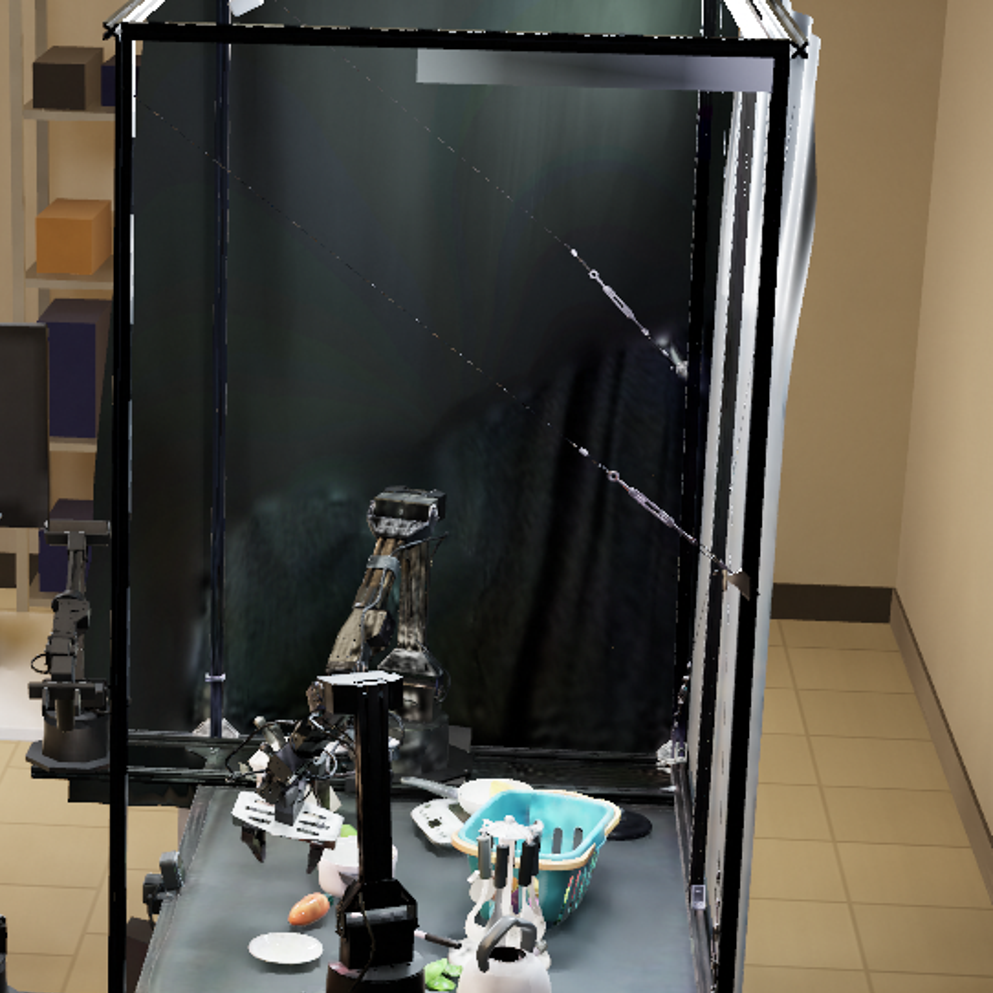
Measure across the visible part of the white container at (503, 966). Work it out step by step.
Actual size ≈ 10.3 cm
Edge pixels: (465, 966), (544, 966)
Size in the image = 544 - 465 = 79 px
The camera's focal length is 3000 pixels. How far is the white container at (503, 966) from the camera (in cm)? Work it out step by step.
Distance = focal length * actual size / size in the image = 3000 * 10.3 / 79 = 391.1 cm
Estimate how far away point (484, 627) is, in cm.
481.0
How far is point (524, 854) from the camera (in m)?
4.002
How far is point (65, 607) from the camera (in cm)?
458.6
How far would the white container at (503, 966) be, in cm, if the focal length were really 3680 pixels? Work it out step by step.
Distance = focal length * actual size / size in the image = 3680 * 10.3 / 79 = 479.8 cm
